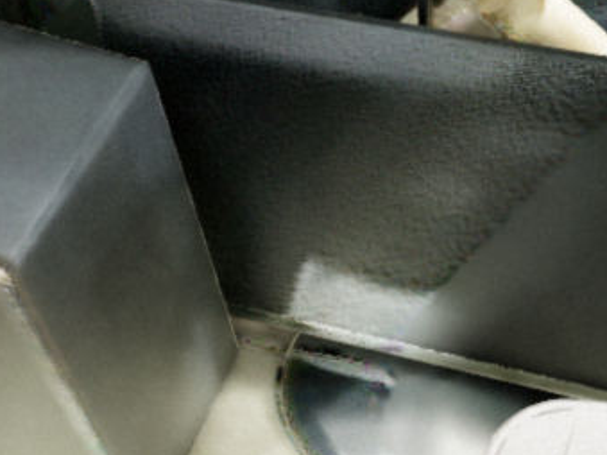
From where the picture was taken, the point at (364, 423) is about 896mm away.
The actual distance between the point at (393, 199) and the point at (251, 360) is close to 242mm.
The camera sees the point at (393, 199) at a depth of 770mm.
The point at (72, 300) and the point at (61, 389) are 64mm apart.
